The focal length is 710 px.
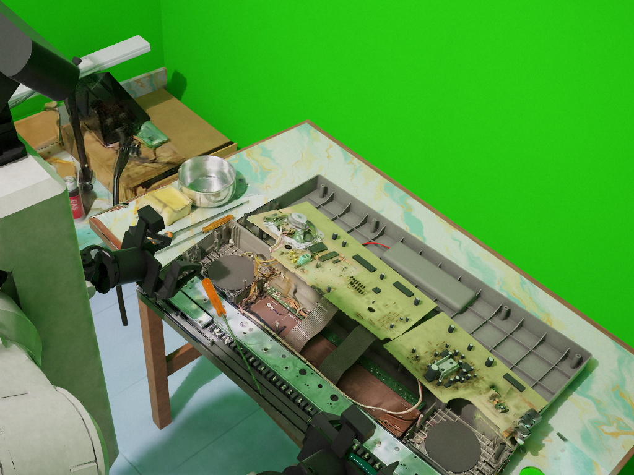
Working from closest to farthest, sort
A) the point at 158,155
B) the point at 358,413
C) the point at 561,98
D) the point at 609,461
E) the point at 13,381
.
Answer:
the point at 13,381 → the point at 358,413 → the point at 609,461 → the point at 561,98 → the point at 158,155

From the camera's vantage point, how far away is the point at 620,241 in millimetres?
1504

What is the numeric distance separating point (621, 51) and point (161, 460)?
156.0 centimetres

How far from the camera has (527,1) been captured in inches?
56.00

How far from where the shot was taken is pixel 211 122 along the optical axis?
2.560 metres

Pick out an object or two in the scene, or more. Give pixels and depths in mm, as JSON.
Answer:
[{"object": "cable", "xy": [397, 413], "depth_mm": 1138}, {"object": "silver metal bowl", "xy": [208, 175], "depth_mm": 1615}, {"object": "orange handled screwdriver", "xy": [217, 299], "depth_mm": 1305}, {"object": "large green circuit board", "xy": [379, 287], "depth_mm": 1349}]

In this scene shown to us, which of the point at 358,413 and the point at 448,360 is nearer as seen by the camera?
the point at 358,413

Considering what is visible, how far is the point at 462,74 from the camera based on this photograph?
5.328ft

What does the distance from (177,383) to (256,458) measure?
1.151 feet

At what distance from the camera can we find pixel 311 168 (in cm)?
167.9

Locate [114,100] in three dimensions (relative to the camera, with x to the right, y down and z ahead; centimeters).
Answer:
(-65.9, -44.6, 231.1)

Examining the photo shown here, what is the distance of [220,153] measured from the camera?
94.47 inches

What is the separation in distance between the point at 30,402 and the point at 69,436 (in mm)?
37

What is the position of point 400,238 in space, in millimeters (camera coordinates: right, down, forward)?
(177, 2, 1502)

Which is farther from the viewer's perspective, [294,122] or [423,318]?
[294,122]

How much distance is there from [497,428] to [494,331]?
233 mm

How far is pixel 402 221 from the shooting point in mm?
1573

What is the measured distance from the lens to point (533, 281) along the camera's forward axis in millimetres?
1477
